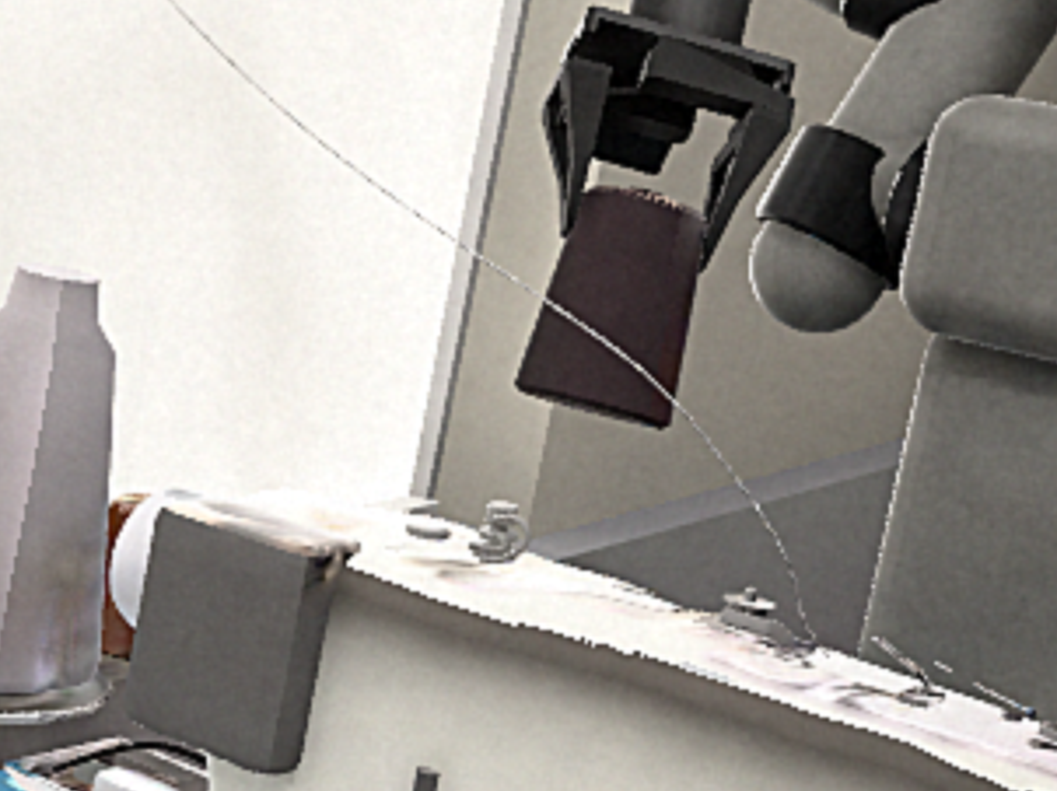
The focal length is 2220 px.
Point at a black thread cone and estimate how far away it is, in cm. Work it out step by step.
Position in the image: (638, 257)
Endpoints: (590, 412), (646, 189)
Span in pixels = sqrt((646 - 590)^2 + (412 - 189)^2) = 230 px
Physical span ≈ 10.6 cm
Distance from the camera = focal length * physical span / span in pixels = 2220 * 10.6 / 230 = 102.3 cm
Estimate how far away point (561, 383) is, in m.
1.00
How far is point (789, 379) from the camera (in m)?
2.60
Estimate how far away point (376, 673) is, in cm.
98.6
